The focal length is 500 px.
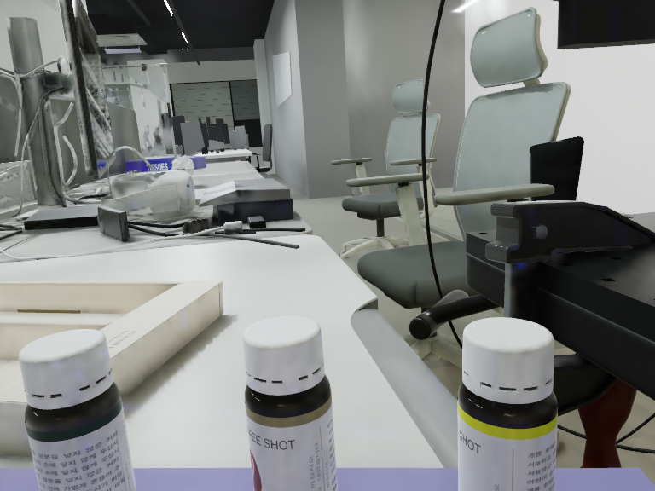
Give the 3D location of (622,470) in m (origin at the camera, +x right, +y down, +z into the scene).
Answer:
(0.109, 0.083, 0.183)

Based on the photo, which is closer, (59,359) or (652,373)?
(59,359)

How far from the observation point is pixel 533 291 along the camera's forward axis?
10.94 inches

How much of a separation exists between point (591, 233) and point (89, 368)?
266 millimetres

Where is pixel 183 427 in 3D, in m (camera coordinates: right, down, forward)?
(-0.068, 0.086, 0.235)

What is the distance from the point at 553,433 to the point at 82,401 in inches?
4.61

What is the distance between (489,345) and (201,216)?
88.0 cm

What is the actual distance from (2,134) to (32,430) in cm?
166.5

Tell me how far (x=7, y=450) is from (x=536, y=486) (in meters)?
0.219

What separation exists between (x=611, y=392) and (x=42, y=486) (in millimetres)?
304

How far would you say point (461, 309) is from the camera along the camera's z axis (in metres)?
0.414

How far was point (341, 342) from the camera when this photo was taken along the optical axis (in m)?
0.322

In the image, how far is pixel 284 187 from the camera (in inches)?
33.35

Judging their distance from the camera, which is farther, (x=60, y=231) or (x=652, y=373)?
(x=60, y=231)

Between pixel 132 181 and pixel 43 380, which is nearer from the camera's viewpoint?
pixel 43 380

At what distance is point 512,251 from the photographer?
0.877 ft

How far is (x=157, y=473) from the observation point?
19.9cm

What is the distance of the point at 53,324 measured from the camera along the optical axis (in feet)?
1.020

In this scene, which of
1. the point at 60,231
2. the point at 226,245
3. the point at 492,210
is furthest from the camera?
the point at 60,231

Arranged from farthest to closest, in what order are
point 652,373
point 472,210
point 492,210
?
point 472,210 → point 492,210 → point 652,373

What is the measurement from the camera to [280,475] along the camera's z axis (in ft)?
0.422

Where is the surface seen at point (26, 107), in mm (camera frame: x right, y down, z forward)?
(-660, -301, 1086)

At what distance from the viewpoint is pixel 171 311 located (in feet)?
1.036
